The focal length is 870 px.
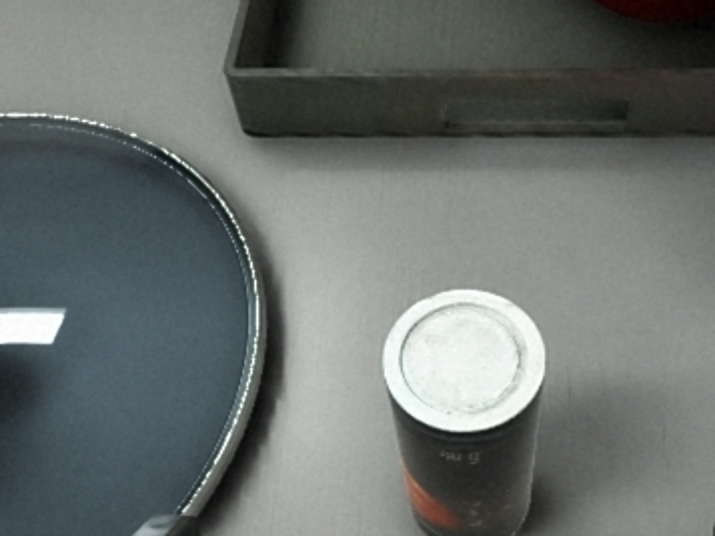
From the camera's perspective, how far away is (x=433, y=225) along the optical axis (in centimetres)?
35.6

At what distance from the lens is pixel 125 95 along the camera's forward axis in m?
0.42

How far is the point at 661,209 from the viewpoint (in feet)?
1.14

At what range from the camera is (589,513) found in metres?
0.28

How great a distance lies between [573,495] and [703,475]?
4.5 cm

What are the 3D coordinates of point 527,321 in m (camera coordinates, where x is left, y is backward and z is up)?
(-0.043, -0.216, -0.014)

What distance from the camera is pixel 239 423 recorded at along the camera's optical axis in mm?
298

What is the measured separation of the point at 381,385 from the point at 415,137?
0.12m

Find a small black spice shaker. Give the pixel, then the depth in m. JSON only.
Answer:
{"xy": [499, 481], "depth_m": 0.229}

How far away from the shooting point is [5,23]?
462 mm

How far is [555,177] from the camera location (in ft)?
1.19

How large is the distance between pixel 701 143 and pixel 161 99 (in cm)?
24.7

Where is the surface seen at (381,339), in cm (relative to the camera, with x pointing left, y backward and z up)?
(-1.0, -32.6, -2.7)

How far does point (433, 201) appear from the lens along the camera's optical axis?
0.36 meters
